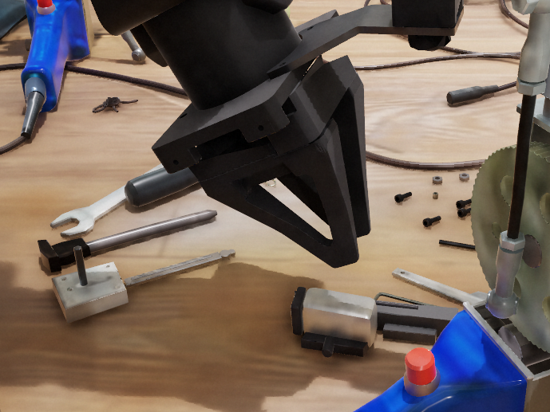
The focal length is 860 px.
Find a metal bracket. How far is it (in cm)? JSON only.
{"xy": [82, 296], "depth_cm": 45.9}
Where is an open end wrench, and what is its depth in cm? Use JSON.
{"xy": [104, 204], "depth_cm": 54.8}
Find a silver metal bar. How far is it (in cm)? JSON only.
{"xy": [460, 296], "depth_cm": 45.9}
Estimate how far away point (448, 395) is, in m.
0.324
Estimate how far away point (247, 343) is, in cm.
43.9
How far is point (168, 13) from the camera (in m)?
0.353
